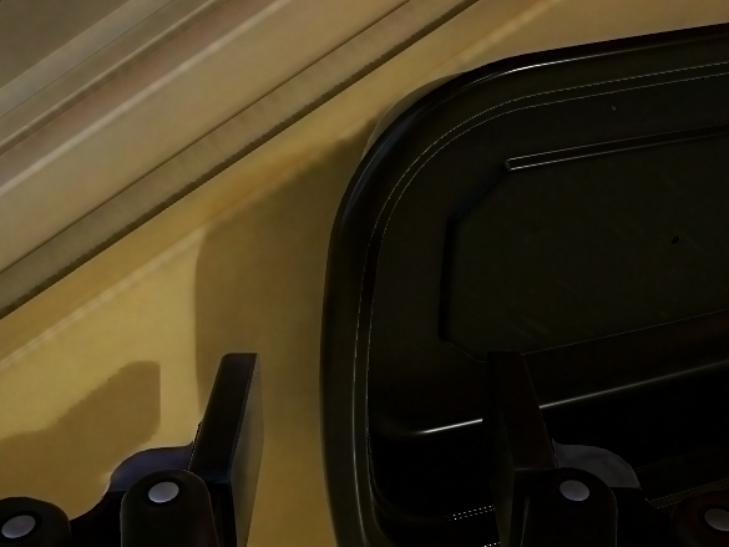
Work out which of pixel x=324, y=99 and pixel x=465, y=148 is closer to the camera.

Pixel x=465, y=148.

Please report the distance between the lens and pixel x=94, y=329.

0.182 m.

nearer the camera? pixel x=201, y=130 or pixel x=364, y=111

Pixel x=364, y=111.

